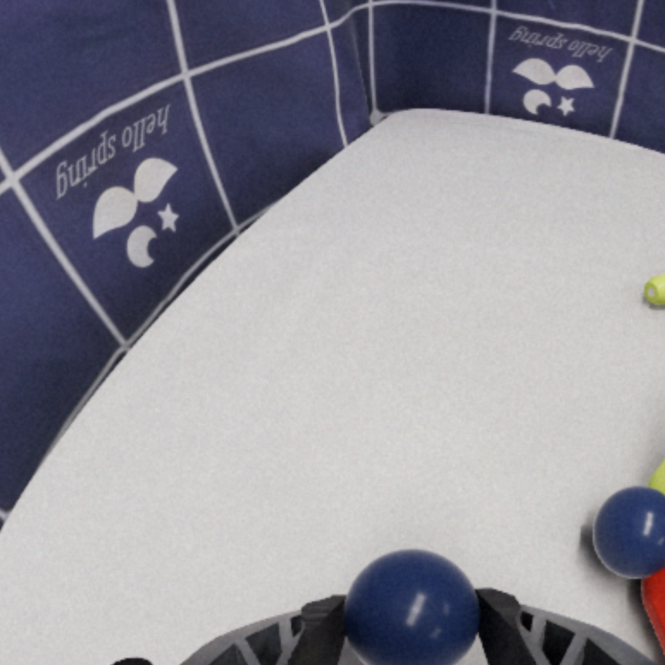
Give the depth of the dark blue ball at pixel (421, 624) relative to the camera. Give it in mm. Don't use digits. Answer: Eighty-three millimetres.
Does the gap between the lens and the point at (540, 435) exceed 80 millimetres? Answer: Yep.
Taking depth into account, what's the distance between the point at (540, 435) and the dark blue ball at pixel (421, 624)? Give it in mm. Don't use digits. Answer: One hundred twenty-nine millimetres.
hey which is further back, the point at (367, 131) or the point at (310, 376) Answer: The point at (367, 131).
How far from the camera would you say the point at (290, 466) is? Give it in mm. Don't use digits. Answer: One hundred ninety-eight millimetres.
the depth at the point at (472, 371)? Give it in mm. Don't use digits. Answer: Two hundred twenty millimetres.
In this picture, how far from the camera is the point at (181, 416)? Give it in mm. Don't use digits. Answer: Two hundred thirty-three millimetres.
